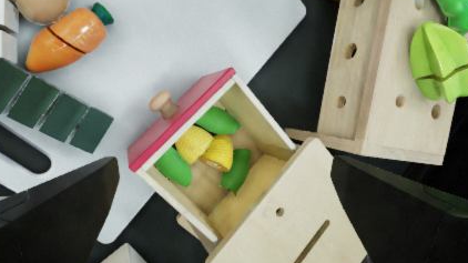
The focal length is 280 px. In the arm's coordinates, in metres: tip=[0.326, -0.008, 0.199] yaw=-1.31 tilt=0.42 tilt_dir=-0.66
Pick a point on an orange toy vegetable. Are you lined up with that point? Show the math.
Orange toy vegetable: pixel (80, 34)
Going straight down, the gripper lands at: (171, 133)
Gap right in the picture ~ -0.062 m
Gap up in the picture ~ 0.079 m
Picture right, in the arm's axes = (cos(yaw), sin(yaw)) = (cos(-1.31), sin(-1.31)) = (0.258, -0.966)
Picture up, in the arm's axes = (-sin(yaw), cos(yaw)) = (0.966, 0.258)
Move = gap right * picture right + gap up * picture up = -0.062 * (0.258, -0.966) + 0.079 * (0.966, 0.258) = (0.060, 0.080) m
New position = tip + move = (0.326, -0.008) + (0.060, 0.080) = (0.386, 0.072) m
Distance to move = sqrt(0.060**2 + 0.080**2) = 0.100 m
Lined up (within 0.02 m)? 0.100 >= 0.02, so no
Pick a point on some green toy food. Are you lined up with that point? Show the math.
Green toy food: pixel (443, 42)
Going straight down, the gripper lands at: (171, 133)
Gap right in the picture ~ 0.222 m
Gap up in the picture ~ 0.076 m
Picture right, in the arm's axes = (cos(yaw), sin(yaw)) = (cos(-1.31), sin(-1.31)) = (0.258, -0.966)
Picture up, in the arm's axes = (-sin(yaw), cos(yaw)) = (0.966, 0.258)
Move = gap right * picture right + gap up * picture up = 0.222 * (0.258, -0.966) + 0.076 * (0.966, 0.258) = (0.131, -0.195) m
New position = tip + move = (0.326, -0.008) + (0.131, -0.195) = (0.457, -0.203) m
Distance to move = sqrt(0.131**2 + (-0.195)**2) = 0.235 m
Lined up (within 0.02 m)? 0.235 >= 0.02, so no
